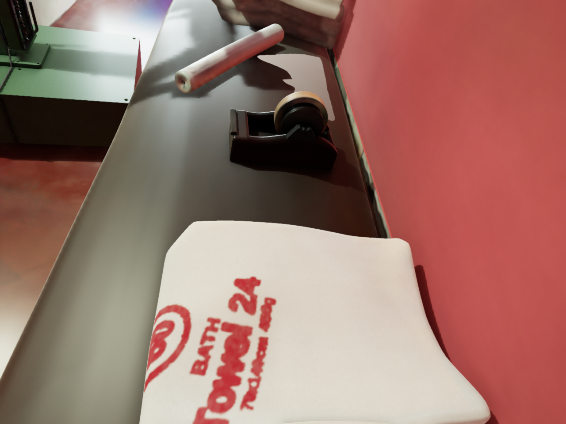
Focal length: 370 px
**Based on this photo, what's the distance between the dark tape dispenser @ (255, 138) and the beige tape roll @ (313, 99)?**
0.117 m.

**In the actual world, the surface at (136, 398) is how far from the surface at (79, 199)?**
1.036 m.

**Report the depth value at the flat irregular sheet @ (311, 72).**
0.949 m.

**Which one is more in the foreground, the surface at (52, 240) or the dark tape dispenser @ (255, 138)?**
The dark tape dispenser @ (255, 138).

